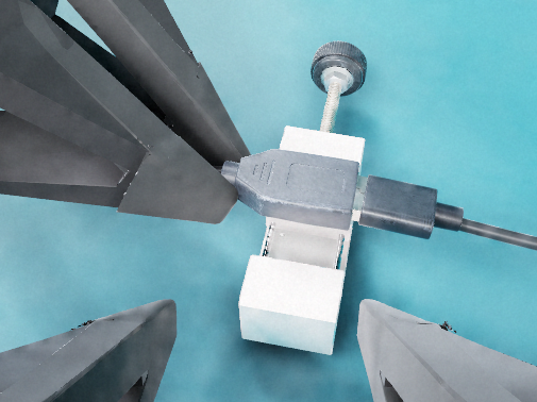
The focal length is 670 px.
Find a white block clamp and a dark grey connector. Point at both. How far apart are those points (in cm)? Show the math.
White block clamp: pixel (313, 268), depth ≈ 17.1 cm
Dark grey connector: pixel (266, 180), depth ≈ 16.8 cm
Offset across the image ≈ 2.5 cm
Depth offset = 17.1 - 16.8 = 0.3 cm
Total distance = sqrt(offset across the image^2 + depth offset^2) = sqrt(2.5^2 + 0.3^2) = 2.5 cm
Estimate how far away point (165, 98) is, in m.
0.169
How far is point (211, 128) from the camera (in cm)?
17.0
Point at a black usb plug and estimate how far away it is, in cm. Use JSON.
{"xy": [390, 204], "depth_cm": 16.6}
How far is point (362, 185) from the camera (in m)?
0.171
